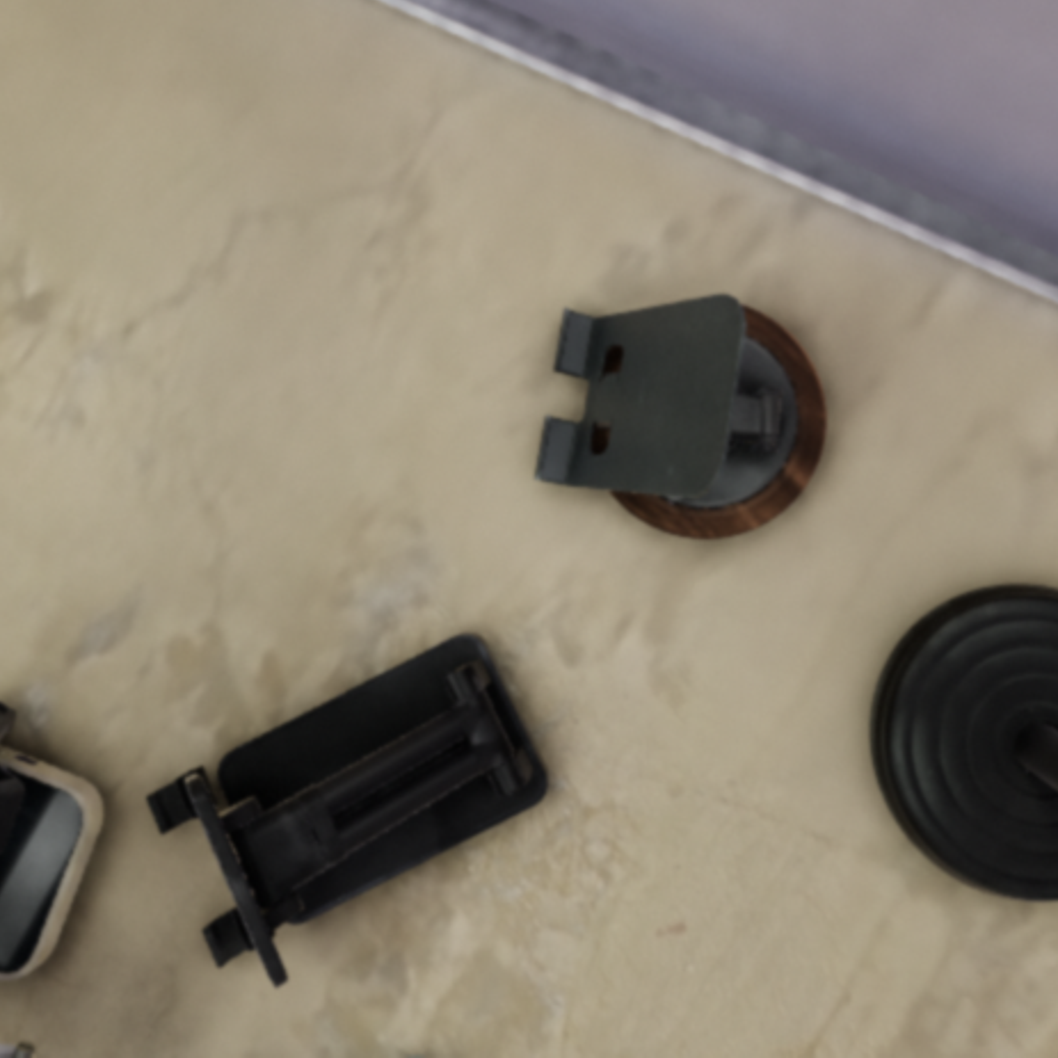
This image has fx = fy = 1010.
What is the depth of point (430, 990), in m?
0.387
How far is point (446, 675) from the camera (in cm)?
39.0
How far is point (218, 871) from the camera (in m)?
0.397
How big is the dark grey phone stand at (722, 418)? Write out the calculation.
Real size ≈ 9.3 cm
Opposite edges: (587, 395), (824, 436)
Apparent size = sqrt((824 - 587)^2 + (436 - 395)^2) = 241 px
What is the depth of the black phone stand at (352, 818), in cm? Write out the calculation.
Real size ≈ 11.8 cm
Opposite edges: (226, 883), (527, 729)
Apparent size = sqrt((527 - 226)^2 + (883 - 729)^2) = 338 px
Distance = focal length * real size / apparent size = 1010 * 11.8 / 338 = 35.3 cm
